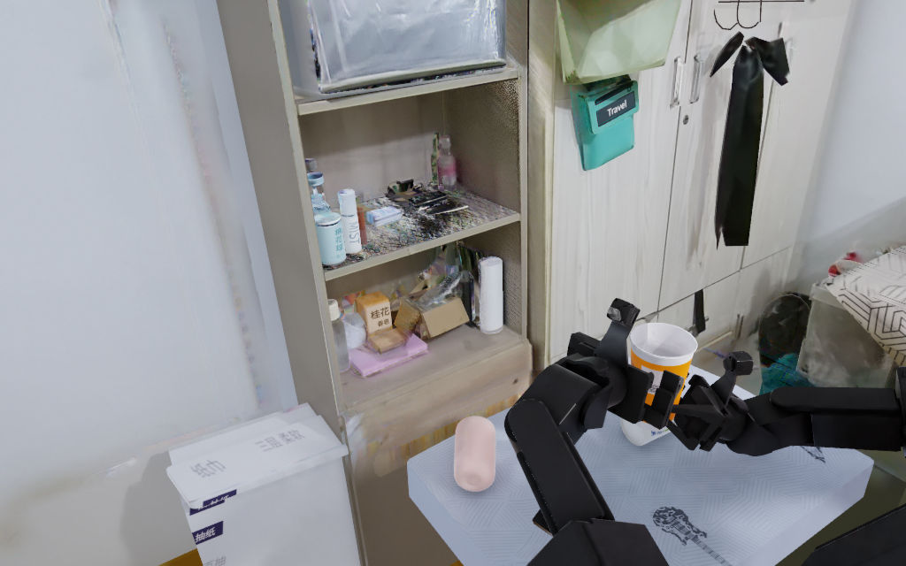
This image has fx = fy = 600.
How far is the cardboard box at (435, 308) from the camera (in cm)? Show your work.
True size ≈ 17.0 cm
Opposite edges: (395, 325), (460, 299)
Size in the image = sqrt((460 - 395)^2 + (325 - 299)^2) = 70 px
Distance = focal length * true size / size in the image = 600 * 17.0 / 70 = 145.7 cm
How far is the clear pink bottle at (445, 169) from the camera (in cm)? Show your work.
True size ≈ 13.1 cm
Opposite edges: (444, 135), (447, 190)
Size in the image = sqrt((447 - 444)^2 + (190 - 135)^2) = 55 px
Distance = focal length * true size / size in the image = 600 * 13.1 / 55 = 142.9 cm
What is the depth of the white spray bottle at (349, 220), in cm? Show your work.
True size ≈ 12.3 cm
Opposite edges: (345, 189), (353, 252)
Size in the image = sqrt((353 - 345)^2 + (252 - 189)^2) = 64 px
Distance = focal length * true size / size in the image = 600 * 12.3 / 64 = 115.3 cm
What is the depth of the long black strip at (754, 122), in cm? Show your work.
True size ≈ 46.4 cm
Opposite edges: (739, 245), (765, 40)
Size in the image = sqrt((765 - 739)^2 + (245 - 40)^2) = 207 px
Distance = focal length * true size / size in the image = 600 * 46.4 / 207 = 134.5 cm
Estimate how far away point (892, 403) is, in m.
0.79
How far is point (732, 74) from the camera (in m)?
1.30
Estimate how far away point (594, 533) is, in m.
0.49
